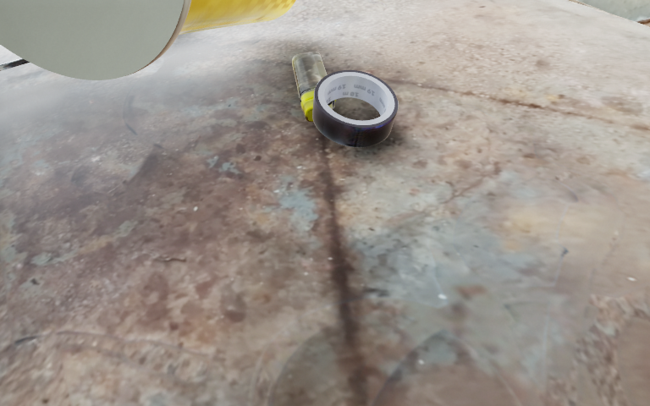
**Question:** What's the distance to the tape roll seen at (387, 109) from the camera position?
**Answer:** 23.7 cm

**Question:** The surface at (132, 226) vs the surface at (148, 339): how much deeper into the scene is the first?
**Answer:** 4.5 cm

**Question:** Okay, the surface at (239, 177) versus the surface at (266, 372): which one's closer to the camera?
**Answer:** The surface at (266, 372)

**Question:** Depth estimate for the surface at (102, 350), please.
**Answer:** 16.5 cm

